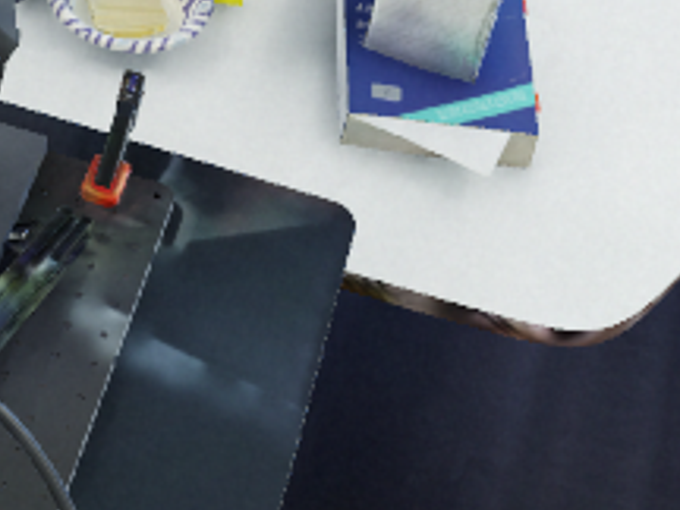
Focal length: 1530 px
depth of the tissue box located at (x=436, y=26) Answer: 1.38 meters
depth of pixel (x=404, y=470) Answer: 2.09 meters
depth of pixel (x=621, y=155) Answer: 1.47 meters
